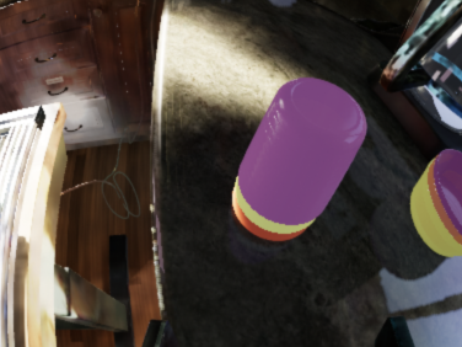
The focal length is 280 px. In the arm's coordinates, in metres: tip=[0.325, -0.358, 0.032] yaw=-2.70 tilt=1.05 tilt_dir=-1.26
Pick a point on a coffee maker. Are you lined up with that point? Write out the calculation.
Coffee maker: pixel (441, 54)
Where the gripper would land if lowered straight down: (243, 321)
Offset right in the image ≈ 0.222 m
Offset up in the image ≈ 0.281 m
Image right, in the arm's axes = (cos(yaw), sin(yaw)) = (cos(-2.70), sin(-2.70)) = (-0.904, -0.427)
Image up, in the arm's axes = (-sin(yaw), cos(yaw)) = (0.427, -0.904)
Move = offset right × image right + offset up × image up = 0.222 × (-0.904, -0.427) + 0.281 × (0.427, -0.904) = (-0.081, -0.349) m
New position = tip + move = (0.325, -0.358) + (-0.081, -0.349) = (0.244, -0.707) m
Distance to move = √((-0.081)² + (-0.349)²) = 0.358 m
Lined up (within 0.02 m)? 0.358 ≥ 0.02, so no
